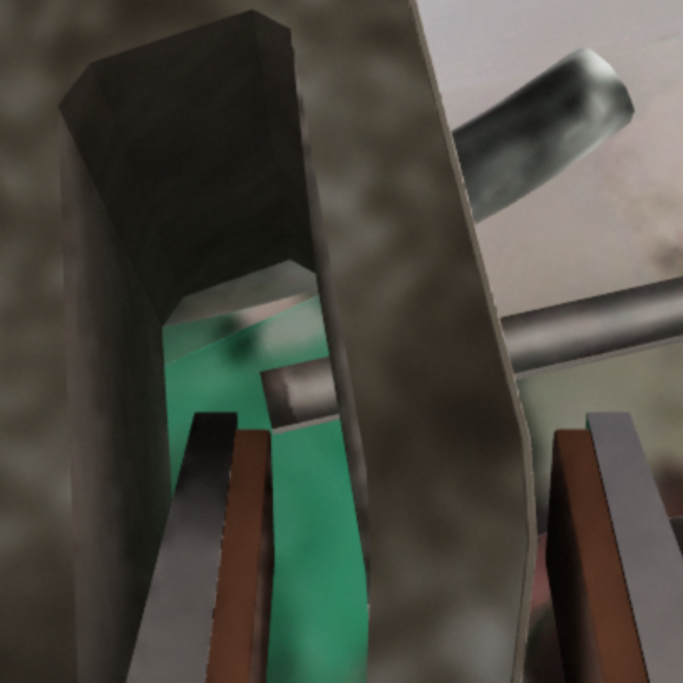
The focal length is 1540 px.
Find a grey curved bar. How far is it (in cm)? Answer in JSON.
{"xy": [519, 151], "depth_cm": 22.3}
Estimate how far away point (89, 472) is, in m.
0.127
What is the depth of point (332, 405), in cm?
21.4
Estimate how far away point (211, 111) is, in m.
0.149
